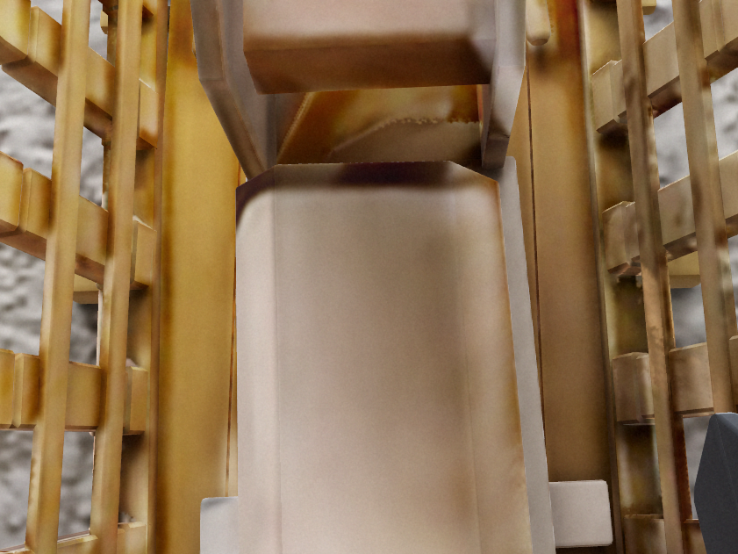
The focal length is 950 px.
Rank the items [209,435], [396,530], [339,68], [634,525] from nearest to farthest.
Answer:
[396,530] < [339,68] < [634,525] < [209,435]

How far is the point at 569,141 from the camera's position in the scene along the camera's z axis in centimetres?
39.2

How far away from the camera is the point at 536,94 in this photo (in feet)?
1.303

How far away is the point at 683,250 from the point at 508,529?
0.448ft

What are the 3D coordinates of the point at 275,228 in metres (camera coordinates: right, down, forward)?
(-0.026, -0.014, 0.267)

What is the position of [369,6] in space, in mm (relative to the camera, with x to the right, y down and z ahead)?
(0, -82, 290)

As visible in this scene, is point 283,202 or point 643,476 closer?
point 283,202

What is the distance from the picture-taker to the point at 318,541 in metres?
0.243

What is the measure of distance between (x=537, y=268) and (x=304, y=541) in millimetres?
175

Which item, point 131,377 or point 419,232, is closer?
point 419,232

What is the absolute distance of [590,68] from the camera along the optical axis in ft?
1.271

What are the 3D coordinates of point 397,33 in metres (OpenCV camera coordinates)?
(0.009, -0.073, 0.287)

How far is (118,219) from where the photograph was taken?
0.348m

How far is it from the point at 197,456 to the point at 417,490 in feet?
0.454

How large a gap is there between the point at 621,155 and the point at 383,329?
16.5cm

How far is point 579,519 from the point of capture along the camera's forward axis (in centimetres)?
34.1

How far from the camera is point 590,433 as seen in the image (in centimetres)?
36.2

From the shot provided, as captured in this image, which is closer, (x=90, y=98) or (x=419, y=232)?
(x=419, y=232)

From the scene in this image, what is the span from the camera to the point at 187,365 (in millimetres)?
370

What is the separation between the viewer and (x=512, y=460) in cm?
26.2

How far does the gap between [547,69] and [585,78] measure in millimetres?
18

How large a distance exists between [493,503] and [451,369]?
0.037 m

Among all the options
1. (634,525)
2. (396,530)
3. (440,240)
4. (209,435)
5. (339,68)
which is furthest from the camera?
(209,435)
